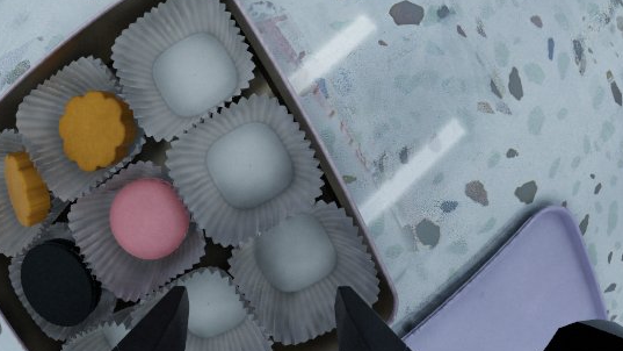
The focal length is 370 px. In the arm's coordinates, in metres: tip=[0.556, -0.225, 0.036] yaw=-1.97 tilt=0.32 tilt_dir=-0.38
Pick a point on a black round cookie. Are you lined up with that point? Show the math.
Black round cookie: pixel (46, 264)
Spot straight below the gripper: (263, 237)
Gap right in the image ≈ -0.109 m
Gap up in the image ≈ -0.005 m
Image right, in the arm's axes = (cos(yaw), sin(yaw)) = (cos(-1.97), sin(-1.97)) = (-0.389, -0.921)
Image up, in the arm's axes = (-sin(yaw), cos(yaw)) = (0.921, -0.389)
Move = gap right × image right + gap up × image up = -0.109 × (-0.389, -0.921) + (-0.005) × (0.921, -0.389) = (0.038, 0.102) m
New position = tip + move = (0.556, -0.225) + (0.038, 0.102) = (0.594, -0.123) m
Length of the move = √(0.038² + 0.102²) = 0.109 m
Lined up (within 0.02 m)? 0.109 ≥ 0.02, so no
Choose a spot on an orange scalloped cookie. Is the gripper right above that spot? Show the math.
Orange scalloped cookie: pixel (96, 119)
Spot straight below the gripper: (263, 237)
Gap right in the image ≈ -0.083 m
Gap up in the image ≈ 0.065 m
Image right, in the arm's axes = (cos(yaw), sin(yaw)) = (cos(-1.97), sin(-1.97)) = (-0.389, -0.921)
Image up, in the arm's axes = (-sin(yaw), cos(yaw)) = (0.921, -0.389)
Move = gap right × image right + gap up × image up = -0.083 × (-0.389, -0.921) + 0.065 × (0.921, -0.389) = (0.092, 0.051) m
New position = tip + move = (0.556, -0.225) + (0.092, 0.051) = (0.648, -0.174) m
Length of the move = √(0.092² + 0.051²) = 0.105 m
Lined up (within 0.02 m)? 0.105 ≥ 0.02, so no
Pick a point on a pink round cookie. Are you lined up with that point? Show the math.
Pink round cookie: pixel (143, 226)
Spot straight below the gripper: (263, 237)
Gap right in the image ≈ -0.060 m
Gap up in the image ≈ 0.011 m
Image right, in the arm's axes = (cos(yaw), sin(yaw)) = (cos(-1.97), sin(-1.97)) = (-0.389, -0.921)
Image up, in the arm's axes = (-sin(yaw), cos(yaw)) = (0.921, -0.389)
Move = gap right × image right + gap up × image up = -0.060 × (-0.389, -0.921) + 0.011 × (0.921, -0.389) = (0.033, 0.051) m
New position = tip + move = (0.556, -0.225) + (0.033, 0.051) = (0.589, -0.174) m
Length of the move = √(0.033² + 0.051²) = 0.061 m
Lined up (within 0.02 m)? 0.061 ≥ 0.02, so no
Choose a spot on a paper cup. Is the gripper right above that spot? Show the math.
Paper cup: pixel (211, 177)
Spot straight below the gripper: (263, 237)
Gap right in the image ≈ -0.028 m
Gap up in the image ≈ 0.032 m
Image right, in the arm's axes = (cos(yaw), sin(yaw)) = (cos(-1.97), sin(-1.97)) = (-0.389, -0.921)
Image up, in the arm's axes = (-sin(yaw), cos(yaw)) = (0.921, -0.389)
Move = gap right × image right + gap up × image up = -0.028 × (-0.389, -0.921) + 0.032 × (0.921, -0.389) = (0.040, 0.013) m
New position = tip + move = (0.556, -0.225) + (0.040, 0.013) = (0.596, -0.212) m
Length of the move = √(0.040² + 0.013²) = 0.042 m
Lined up (within 0.02 m)? 0.042 ≥ 0.02, so no
